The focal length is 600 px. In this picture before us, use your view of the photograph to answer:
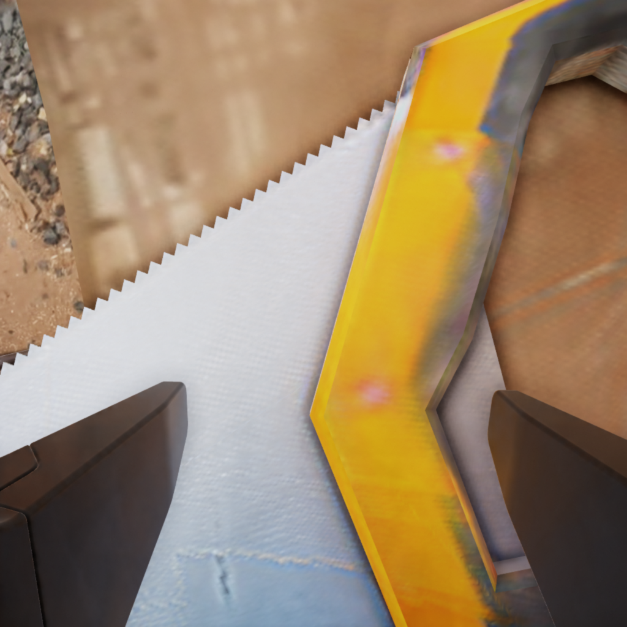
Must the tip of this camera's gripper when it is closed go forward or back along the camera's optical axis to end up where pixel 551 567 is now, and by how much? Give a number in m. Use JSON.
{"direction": "back", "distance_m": 0.025}

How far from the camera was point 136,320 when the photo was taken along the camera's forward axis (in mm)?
140

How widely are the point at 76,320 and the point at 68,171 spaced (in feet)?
0.143

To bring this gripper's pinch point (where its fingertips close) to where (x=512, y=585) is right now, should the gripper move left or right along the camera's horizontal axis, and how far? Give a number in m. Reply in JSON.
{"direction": "right", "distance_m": 0.038}

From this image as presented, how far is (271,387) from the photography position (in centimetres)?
13.9

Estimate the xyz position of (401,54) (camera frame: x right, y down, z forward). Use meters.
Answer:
(0.023, -0.068, 0.157)

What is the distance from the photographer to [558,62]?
0.455ft

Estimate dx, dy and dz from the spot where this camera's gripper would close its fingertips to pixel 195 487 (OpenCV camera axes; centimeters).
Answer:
(-3.2, 2.2, 2.7)

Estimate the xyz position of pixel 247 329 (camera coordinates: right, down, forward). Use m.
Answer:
(-0.015, 0.004, 0.140)

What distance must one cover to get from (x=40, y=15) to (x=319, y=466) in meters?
0.140

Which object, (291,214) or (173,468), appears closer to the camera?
(173,468)

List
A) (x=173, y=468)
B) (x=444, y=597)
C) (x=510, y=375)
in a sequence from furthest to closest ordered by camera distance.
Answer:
1. (x=510, y=375)
2. (x=444, y=597)
3. (x=173, y=468)

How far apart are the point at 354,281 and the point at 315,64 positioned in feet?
0.210

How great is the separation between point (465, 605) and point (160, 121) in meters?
0.137

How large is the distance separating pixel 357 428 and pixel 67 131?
4.28 inches

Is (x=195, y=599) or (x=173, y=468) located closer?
(x=173, y=468)

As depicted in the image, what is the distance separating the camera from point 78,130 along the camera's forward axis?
158 mm

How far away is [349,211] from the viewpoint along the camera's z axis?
0.466 feet

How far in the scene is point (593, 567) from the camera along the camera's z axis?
0.076 metres

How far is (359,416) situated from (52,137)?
0.109 meters

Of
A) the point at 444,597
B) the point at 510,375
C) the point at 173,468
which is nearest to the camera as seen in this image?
the point at 173,468

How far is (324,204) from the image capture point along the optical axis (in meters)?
0.142

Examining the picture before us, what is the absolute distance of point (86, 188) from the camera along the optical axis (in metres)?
0.156

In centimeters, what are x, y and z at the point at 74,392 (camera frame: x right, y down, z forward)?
(-5.6, 1.8, 13.9)

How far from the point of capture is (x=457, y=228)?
132 mm

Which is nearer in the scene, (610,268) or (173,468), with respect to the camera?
(173,468)

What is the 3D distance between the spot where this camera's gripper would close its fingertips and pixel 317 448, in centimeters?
3.1
